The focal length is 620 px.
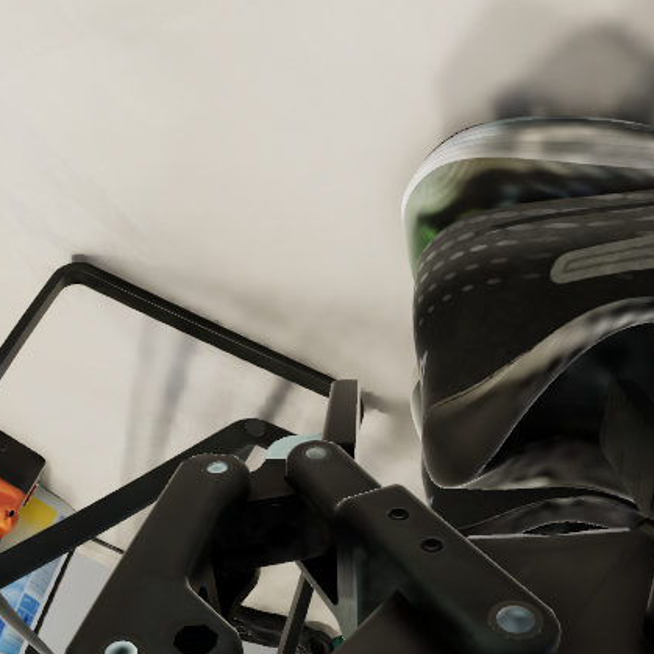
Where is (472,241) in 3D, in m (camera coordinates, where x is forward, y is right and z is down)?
(0.178, 0.042, -0.025)

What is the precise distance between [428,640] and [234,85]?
0.197 m

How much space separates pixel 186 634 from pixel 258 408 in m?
0.296

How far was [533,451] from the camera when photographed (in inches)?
6.70

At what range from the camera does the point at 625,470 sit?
0.142 meters

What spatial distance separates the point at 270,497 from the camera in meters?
0.114

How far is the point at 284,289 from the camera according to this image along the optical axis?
0.943 ft

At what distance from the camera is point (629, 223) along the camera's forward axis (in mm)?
153

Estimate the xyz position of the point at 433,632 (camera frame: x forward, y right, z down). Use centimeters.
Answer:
(7.5, 1.4, 4.1)

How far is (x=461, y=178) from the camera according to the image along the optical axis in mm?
191

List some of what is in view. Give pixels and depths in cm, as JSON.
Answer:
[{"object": "black wire rack", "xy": [130, 501], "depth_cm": 26.0}]

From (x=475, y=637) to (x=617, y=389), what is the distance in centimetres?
10.4

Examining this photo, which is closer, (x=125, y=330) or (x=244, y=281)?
(x=244, y=281)

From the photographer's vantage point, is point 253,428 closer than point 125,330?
Yes

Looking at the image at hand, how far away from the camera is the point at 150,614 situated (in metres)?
0.077

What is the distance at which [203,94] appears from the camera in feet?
0.725

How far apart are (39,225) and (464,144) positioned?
0.223m
